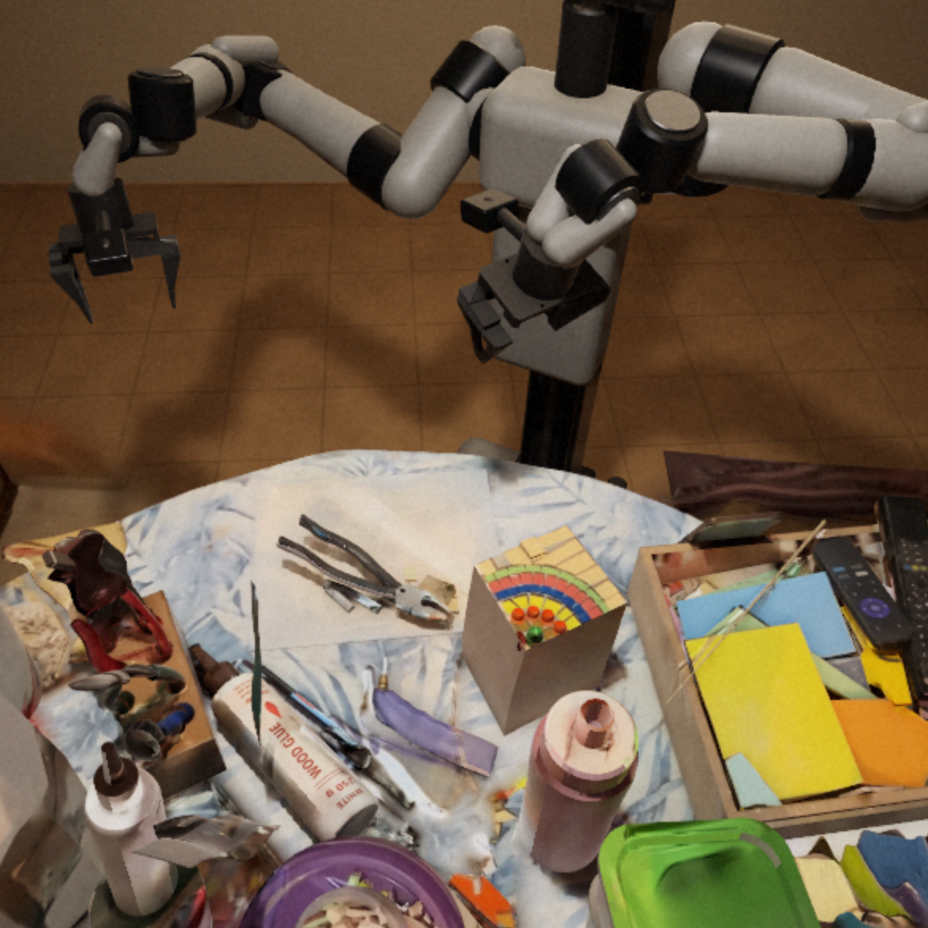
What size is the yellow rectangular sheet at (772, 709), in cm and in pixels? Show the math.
Actual span ≈ 15.8 cm
Endpoints: (746, 630), (802, 799)
Apparent span = sqrt((802 - 746)^2 + (799 - 630)^2) = 178 px
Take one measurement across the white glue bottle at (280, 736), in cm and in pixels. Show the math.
Actual span ≈ 5.6 cm
Endpoints: (254, 761), (301, 719)
Apparent span = sqrt((301 - 254)^2 + (761 - 719)^2) = 63 px
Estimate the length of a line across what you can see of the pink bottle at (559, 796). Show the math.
Actual span ≈ 7.3 cm
Endpoints: (526, 783), (613, 818)
Apparent span = sqrt((613 - 526)^2 + (818 - 783)^2) = 94 px
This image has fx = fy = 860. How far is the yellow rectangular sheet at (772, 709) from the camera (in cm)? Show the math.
Depth = focal length * actual span / apparent span = 860 * 15.8 / 178 = 76.3 cm
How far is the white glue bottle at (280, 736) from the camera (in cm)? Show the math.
Depth = focal length * actual span / apparent span = 860 * 5.6 / 63 = 76.4 cm
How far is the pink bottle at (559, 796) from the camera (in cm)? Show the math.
Depth = focal length * actual span / apparent span = 860 * 7.3 / 94 = 66.8 cm
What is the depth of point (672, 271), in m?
2.62
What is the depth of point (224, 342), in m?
2.38
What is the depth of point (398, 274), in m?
2.59
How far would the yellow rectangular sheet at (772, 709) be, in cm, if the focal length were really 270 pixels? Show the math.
Depth = focal length * actual span / apparent span = 270 * 15.8 / 178 = 24.0 cm
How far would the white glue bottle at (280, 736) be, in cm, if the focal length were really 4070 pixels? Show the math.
Depth = focal length * actual span / apparent span = 4070 * 5.6 / 63 = 361.8 cm
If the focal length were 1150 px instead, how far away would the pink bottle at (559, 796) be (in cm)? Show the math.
Depth = focal length * actual span / apparent span = 1150 * 7.3 / 94 = 89.3 cm
